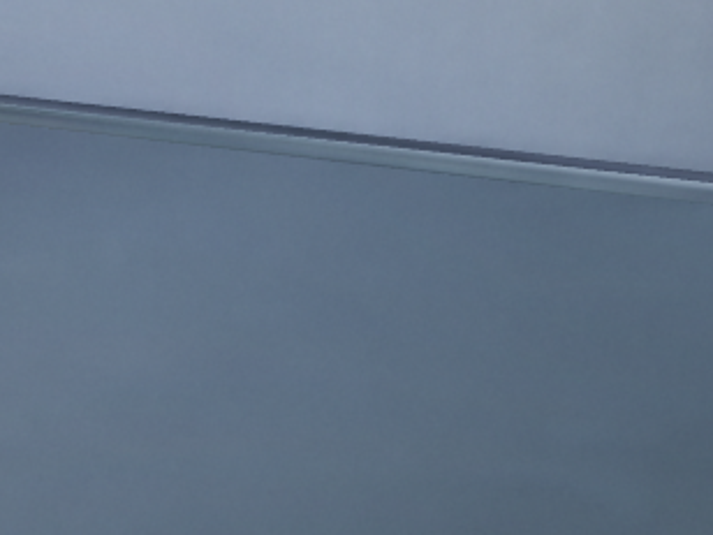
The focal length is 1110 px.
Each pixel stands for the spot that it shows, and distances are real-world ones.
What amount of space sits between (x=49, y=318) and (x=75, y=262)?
2.9cm

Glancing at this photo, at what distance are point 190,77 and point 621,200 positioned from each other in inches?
6.48

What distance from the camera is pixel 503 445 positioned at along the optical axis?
27.6 centimetres

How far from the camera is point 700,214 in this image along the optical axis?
0.37 m

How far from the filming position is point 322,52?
404 mm

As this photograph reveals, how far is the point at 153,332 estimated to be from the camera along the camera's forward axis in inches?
12.17

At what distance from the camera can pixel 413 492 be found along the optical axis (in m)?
0.26

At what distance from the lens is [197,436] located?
274mm

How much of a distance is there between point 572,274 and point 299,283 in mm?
83

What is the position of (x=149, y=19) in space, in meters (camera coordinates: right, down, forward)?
(-0.077, -0.092, 0.410)

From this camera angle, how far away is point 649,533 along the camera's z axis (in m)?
0.25

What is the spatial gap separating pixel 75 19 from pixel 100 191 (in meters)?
0.08

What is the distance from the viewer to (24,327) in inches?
12.15

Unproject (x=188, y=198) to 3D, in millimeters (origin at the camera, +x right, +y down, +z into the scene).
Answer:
(-57, -23, 372)

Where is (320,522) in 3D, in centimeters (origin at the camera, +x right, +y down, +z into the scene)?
(-0.8, 5.8, 25.2)

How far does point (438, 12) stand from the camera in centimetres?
38.8

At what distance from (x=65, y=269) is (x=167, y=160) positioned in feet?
0.24
